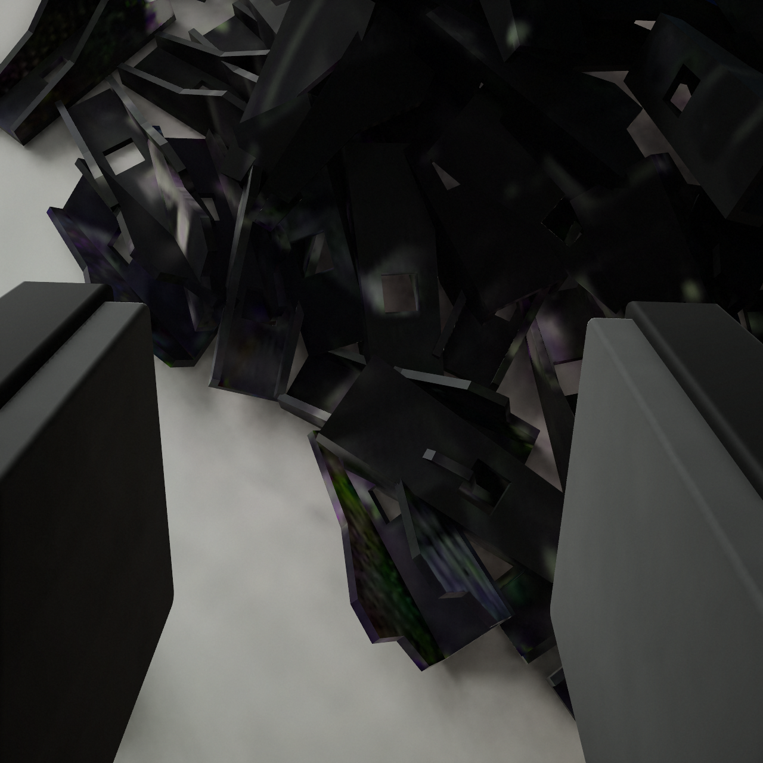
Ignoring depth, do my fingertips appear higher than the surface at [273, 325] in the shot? No.
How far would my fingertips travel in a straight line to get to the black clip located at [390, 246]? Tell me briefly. I estimate 0.097 meters.
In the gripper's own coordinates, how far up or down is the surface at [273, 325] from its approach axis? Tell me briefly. The gripper should go 0.026 meters down.
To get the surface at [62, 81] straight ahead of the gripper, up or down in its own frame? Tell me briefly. The gripper should go up.
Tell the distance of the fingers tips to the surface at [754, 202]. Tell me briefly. It measures 0.103 meters.
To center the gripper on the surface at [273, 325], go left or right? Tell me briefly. Left for the surface at [273, 325].
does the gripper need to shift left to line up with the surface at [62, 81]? yes
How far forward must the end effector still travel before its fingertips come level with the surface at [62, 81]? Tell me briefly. 0.135 meters from the fingertips.
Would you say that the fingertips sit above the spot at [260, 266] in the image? No.
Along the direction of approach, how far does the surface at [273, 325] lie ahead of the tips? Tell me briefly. 0.102 meters ahead.
